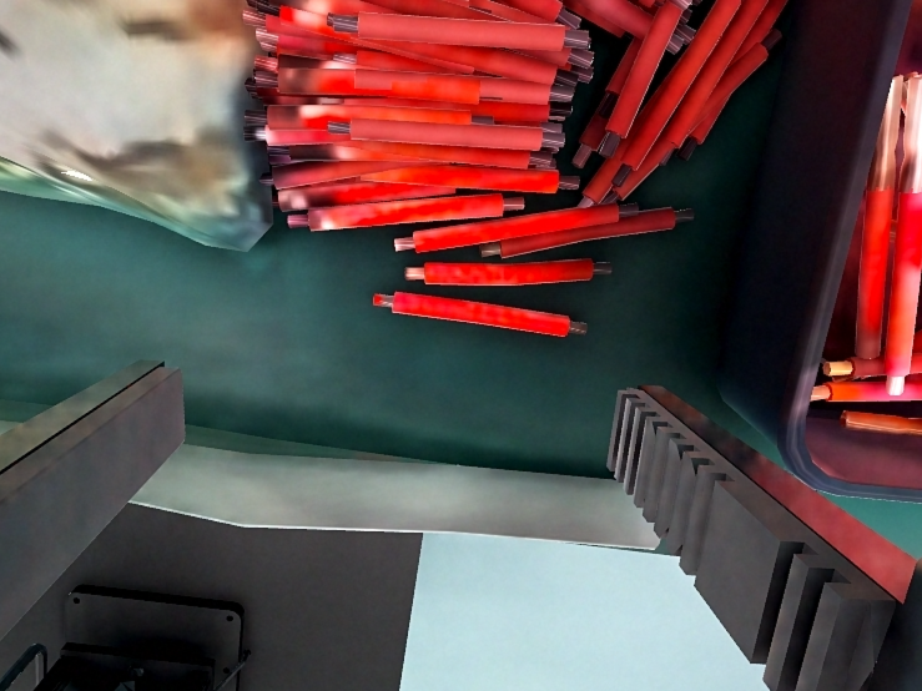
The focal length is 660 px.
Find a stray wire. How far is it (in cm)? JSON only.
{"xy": [467, 312], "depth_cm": 16.1}
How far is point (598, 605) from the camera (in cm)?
103.3
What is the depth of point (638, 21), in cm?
13.7
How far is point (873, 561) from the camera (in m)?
0.051
